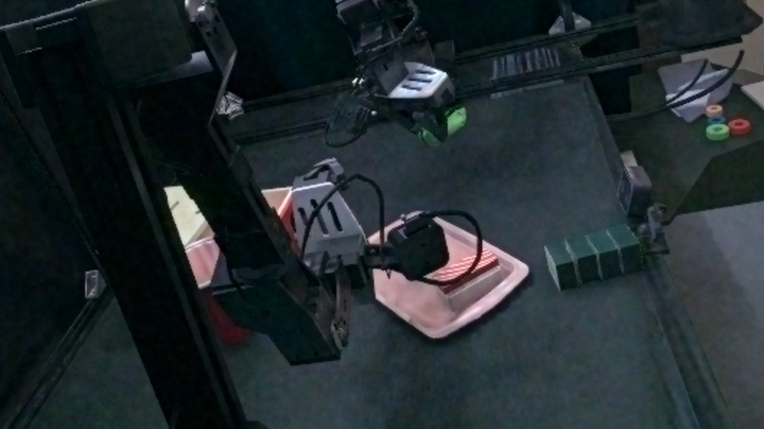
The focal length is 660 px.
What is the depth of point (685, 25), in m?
1.092
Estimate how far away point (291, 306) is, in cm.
49.6
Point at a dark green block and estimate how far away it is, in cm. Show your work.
Location: (633, 246)
Edge pixels: (618, 225), (636, 271)
Apparent size = √((636 - 618)² + (271 - 225)²) = 49 px
True size ≈ 5.1 cm
Depth = focal length · true size / apparent size = 660 · 5.1 / 49 = 68.7 cm
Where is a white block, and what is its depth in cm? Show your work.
Location: (493, 280)
Edge pixels: (440, 300), (503, 279)
Apparent size = √((503 - 440)² + (300 - 279)²) = 66 px
True size ≈ 7.5 cm
Depth = focal length · true size / apparent size = 660 · 7.5 / 66 = 75.0 cm
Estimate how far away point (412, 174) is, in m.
1.031
